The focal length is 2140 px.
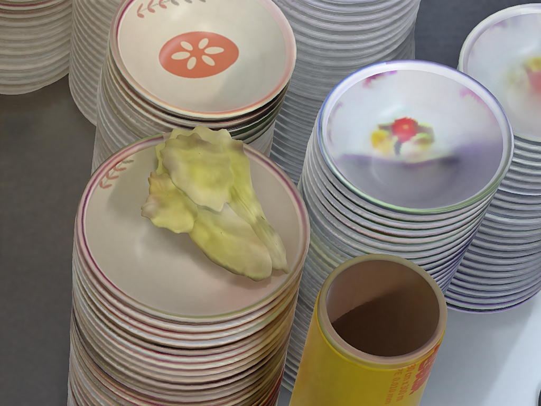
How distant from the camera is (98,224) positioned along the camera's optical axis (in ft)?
4.716

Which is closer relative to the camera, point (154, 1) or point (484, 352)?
point (154, 1)

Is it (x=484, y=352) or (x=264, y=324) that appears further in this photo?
(x=484, y=352)

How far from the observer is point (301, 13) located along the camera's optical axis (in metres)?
1.580

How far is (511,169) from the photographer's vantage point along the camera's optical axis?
60.36 inches

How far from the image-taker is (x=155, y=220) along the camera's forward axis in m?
1.416

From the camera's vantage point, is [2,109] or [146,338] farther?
[2,109]

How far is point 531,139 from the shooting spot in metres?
1.496

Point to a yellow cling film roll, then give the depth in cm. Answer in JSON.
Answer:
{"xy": [383, 301], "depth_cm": 142.7}

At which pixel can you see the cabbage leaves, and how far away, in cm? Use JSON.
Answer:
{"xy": [207, 186], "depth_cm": 142.1}

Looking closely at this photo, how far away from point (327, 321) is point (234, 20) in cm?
29.1

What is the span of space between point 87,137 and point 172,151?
39.2 cm

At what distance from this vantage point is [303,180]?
1.465 meters

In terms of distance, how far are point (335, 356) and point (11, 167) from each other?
519 mm

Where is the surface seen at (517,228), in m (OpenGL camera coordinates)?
(0.185, -0.019, -1.600)

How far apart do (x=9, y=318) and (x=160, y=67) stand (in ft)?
0.943

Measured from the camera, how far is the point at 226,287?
144.0 centimetres

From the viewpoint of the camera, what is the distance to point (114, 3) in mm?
1644

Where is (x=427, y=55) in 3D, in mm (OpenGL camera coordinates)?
(128, 120, -1742)
